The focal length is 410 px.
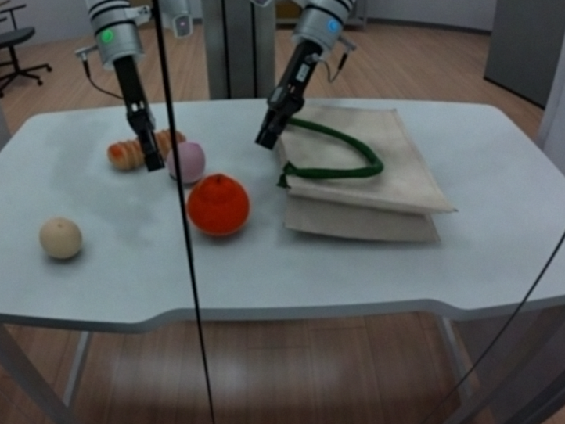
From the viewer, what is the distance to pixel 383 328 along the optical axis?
131.8cm

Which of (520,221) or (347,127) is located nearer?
(520,221)

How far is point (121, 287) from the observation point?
469 millimetres

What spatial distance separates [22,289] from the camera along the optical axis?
0.447 metres

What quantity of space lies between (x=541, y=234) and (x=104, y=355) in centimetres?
121.6

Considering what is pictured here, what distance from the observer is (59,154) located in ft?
2.307

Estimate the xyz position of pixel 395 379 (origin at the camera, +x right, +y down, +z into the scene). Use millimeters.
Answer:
(368, 511, 1169)

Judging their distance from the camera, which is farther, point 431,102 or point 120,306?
point 431,102

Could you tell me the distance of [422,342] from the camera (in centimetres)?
127.7

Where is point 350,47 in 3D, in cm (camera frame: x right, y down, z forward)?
(9.9, -22.0, 52.1)

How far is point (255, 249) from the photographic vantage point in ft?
1.760

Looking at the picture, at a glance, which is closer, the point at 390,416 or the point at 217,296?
the point at 217,296

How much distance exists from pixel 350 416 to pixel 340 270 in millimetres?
768

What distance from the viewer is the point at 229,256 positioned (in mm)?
523

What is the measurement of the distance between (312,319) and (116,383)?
0.662m

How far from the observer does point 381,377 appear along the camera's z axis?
1.175 metres

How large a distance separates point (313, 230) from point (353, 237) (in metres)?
0.057
